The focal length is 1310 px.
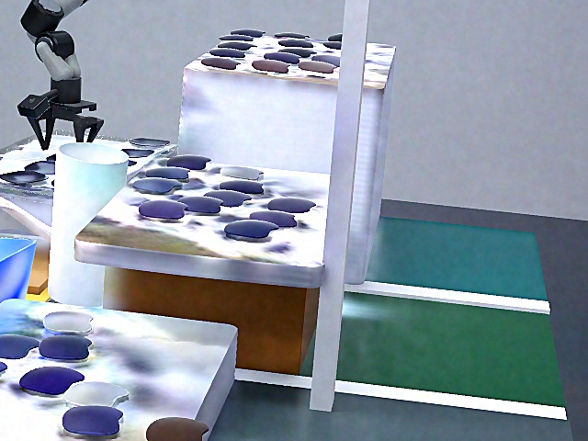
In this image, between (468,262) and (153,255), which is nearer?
(153,255)

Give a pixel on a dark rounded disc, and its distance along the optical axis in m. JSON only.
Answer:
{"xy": [247, 185], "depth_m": 1.927}

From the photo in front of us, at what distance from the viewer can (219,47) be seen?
7.622 ft

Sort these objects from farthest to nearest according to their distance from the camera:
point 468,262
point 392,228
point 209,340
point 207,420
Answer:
point 392,228
point 468,262
point 209,340
point 207,420

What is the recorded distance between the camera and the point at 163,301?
5.824ft

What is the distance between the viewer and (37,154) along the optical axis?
2.529 meters

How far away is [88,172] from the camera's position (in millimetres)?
1904

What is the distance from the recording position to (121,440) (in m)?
1.393

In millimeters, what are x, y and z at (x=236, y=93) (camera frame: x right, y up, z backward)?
(-92, 205, -2108)

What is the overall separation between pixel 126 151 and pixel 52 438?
4.129 feet

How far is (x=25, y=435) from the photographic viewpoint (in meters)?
1.392

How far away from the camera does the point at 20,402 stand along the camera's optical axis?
1.465 metres

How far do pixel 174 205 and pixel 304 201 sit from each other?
19.5cm

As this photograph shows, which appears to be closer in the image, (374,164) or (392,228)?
(374,164)

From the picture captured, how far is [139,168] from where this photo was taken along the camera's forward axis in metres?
2.411

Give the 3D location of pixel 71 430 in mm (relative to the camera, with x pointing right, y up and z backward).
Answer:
(-236, -222, -1392)

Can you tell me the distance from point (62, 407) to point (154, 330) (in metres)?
0.261

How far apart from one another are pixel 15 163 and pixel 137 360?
3.133ft
